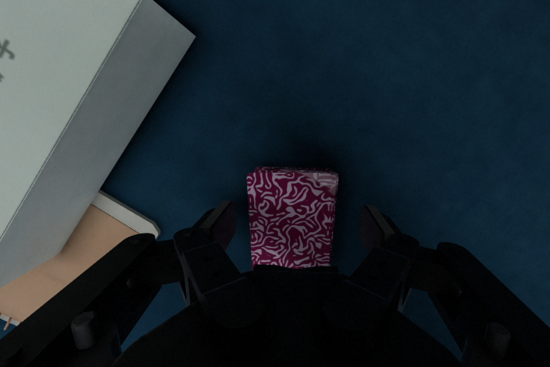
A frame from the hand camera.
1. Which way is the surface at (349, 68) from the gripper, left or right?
Right.
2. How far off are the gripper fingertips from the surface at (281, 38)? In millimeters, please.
About 113 mm.
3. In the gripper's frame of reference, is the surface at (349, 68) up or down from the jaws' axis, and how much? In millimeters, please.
Up 92 mm.
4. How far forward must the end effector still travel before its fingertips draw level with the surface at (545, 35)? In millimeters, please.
About 29 mm.
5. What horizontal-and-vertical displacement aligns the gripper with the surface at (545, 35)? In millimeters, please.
Right 159 mm, up 112 mm.
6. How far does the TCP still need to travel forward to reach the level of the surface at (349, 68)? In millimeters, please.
About 28 mm.
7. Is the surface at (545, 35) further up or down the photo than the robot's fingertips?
Up.
